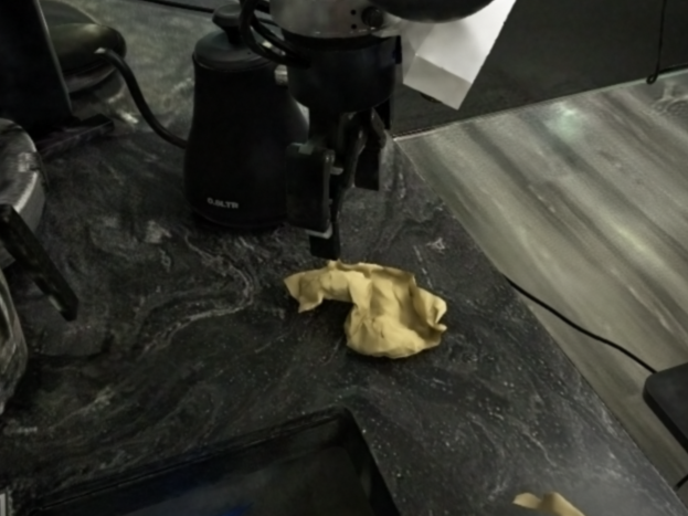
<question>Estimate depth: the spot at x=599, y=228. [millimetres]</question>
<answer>2110</answer>
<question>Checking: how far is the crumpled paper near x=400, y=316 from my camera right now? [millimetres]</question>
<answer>642</answer>
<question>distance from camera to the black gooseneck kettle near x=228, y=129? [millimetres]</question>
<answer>708</answer>
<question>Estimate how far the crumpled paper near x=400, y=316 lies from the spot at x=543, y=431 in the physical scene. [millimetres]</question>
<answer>150</answer>
